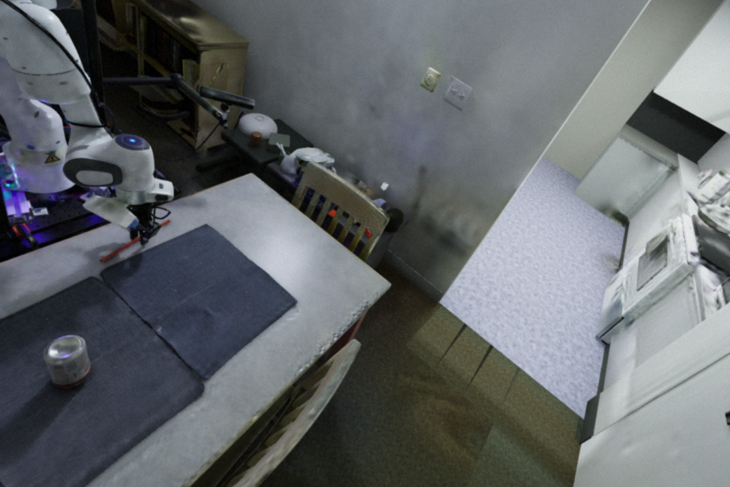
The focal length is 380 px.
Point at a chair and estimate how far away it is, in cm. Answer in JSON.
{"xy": [322, 185], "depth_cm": 156.5}
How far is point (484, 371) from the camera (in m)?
2.198
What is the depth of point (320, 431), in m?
1.645
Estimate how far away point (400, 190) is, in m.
2.281
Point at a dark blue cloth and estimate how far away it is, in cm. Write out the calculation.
Position in the image: (193, 294)
Edges: (155, 331), (237, 248)
Apparent size = √((237 − 155)² + (331 − 248)²) = 117 px
Physical size ≈ 33.8 cm
Distance from the camera = focal length × physical size ÷ apparent size = 380 × 33.8 ÷ 117 = 109.8 cm
